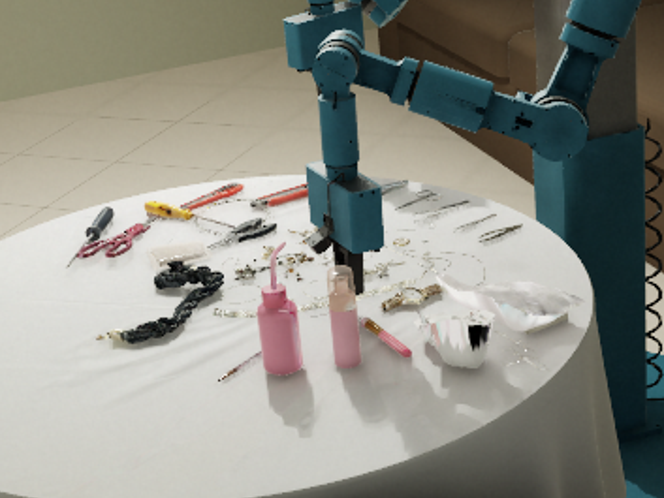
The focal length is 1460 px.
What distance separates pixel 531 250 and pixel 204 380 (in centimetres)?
54.9

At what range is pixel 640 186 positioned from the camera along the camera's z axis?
238.8cm

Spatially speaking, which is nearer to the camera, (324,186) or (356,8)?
(324,186)

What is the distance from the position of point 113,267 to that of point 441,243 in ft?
1.625

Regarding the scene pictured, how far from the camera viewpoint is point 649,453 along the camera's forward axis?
2.507m

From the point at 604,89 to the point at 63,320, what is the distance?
0.920 m

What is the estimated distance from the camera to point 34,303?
2.110 meters

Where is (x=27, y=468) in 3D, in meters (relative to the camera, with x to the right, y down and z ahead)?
(-0.356, 0.257, 1.686)

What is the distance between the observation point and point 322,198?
6.312ft

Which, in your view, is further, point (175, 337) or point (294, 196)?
point (294, 196)

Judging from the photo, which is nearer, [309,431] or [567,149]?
[309,431]

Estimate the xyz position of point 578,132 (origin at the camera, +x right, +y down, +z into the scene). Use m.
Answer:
(0.312, -0.148, 1.869)

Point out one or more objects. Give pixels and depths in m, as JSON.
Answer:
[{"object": "black braided necklace", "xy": [162, 282], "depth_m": 2.100}, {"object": "light pink pump bottle", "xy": [339, 324], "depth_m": 1.813}, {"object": "pink squeeze bottle", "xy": [284, 341], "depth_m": 1.815}, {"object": "translucent plastic bag", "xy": [503, 303], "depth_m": 1.801}, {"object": "crumpled white tissues", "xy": [463, 337], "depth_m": 1.774}]

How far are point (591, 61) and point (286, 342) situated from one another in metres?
0.540

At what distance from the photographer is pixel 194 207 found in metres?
2.390

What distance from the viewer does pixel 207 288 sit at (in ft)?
6.756

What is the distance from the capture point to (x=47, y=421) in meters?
1.784

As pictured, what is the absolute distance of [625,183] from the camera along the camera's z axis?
7.797 feet
